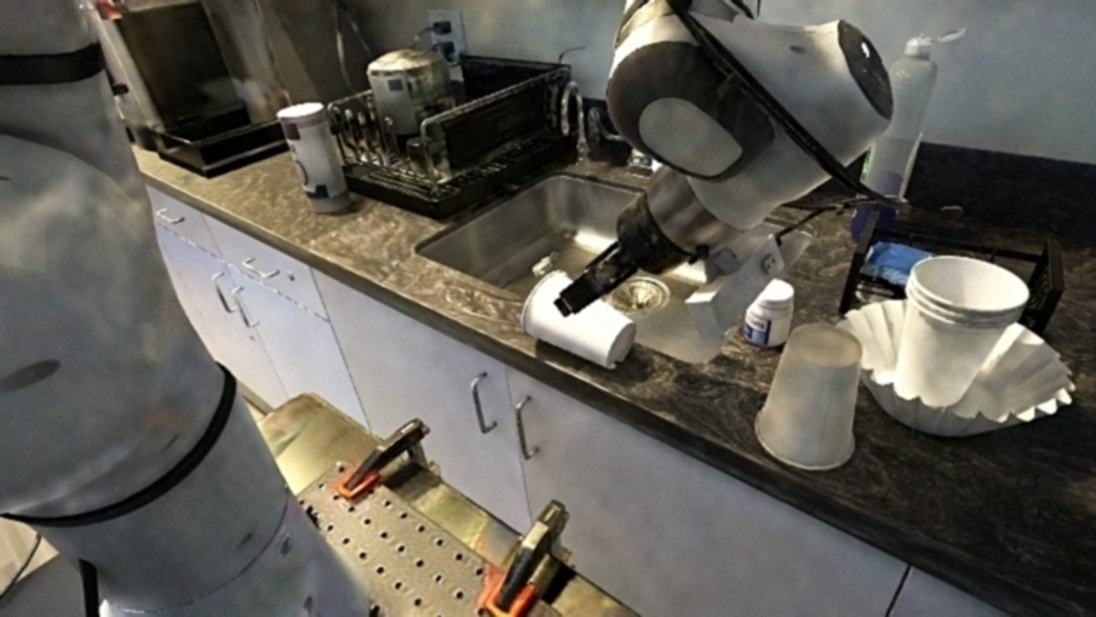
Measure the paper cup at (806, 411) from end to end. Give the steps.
Physical size ≈ 13.2 cm
Edges: (801, 468), (814, 322)
Apparent size = √((814 - 801)² + (468 - 322)²) = 147 px
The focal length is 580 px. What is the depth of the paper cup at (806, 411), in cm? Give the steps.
Distance from the camera = focal length · physical size / apparent size = 580 · 13.2 / 147 = 52.1 cm
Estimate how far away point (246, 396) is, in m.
1.900
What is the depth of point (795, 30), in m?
0.351
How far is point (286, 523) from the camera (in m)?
0.365
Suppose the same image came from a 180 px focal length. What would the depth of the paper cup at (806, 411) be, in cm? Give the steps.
Distance from the camera = focal length · physical size / apparent size = 180 · 13.2 / 147 = 16.2 cm
